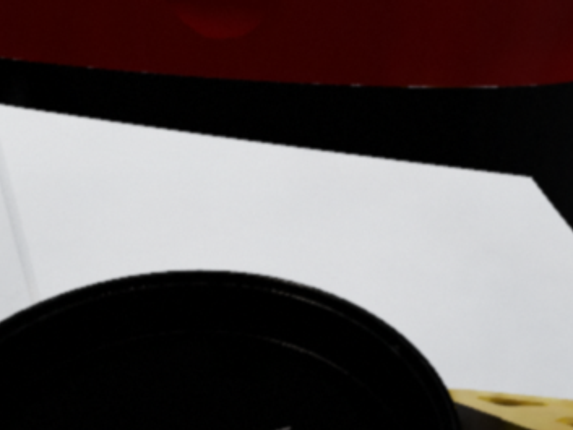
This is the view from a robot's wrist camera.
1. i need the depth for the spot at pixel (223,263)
I'd estimate 0.265 m.
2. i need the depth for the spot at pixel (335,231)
I'd estimate 0.318 m.
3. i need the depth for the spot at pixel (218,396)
I'd estimate 0.067 m.
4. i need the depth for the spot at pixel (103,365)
I'd estimate 0.072 m.
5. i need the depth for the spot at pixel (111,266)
I'd estimate 0.247 m.
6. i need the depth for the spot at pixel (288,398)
I'd estimate 0.068 m.
